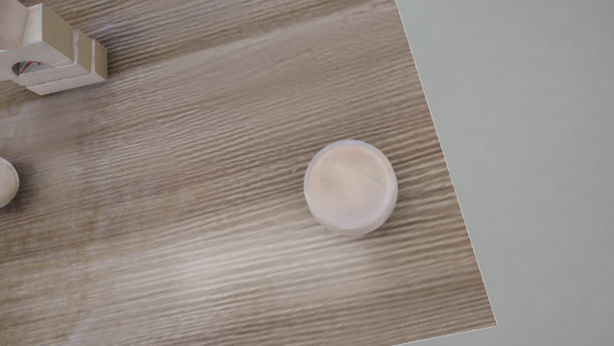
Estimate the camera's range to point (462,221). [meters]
0.246
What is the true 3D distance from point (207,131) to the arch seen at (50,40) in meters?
0.119
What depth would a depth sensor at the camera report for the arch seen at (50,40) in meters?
0.269
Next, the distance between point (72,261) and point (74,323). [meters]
0.042
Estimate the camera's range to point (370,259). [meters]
0.251
